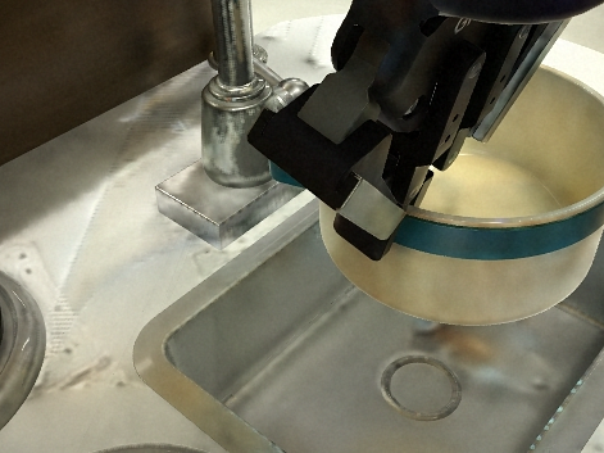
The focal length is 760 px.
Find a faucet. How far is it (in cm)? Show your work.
Location: (237, 57)
Edge pixels: (211, 14), (248, 11)
Span in pixels = √((248 - 211)² + (14 - 11)²) = 37 px
Real span ≈ 1.8 cm
Distance = focal length × real span / span in pixels = 760 × 1.8 / 37 = 37.0 cm
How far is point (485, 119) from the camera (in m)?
0.255
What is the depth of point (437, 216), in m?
0.260
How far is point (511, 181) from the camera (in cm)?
36.6
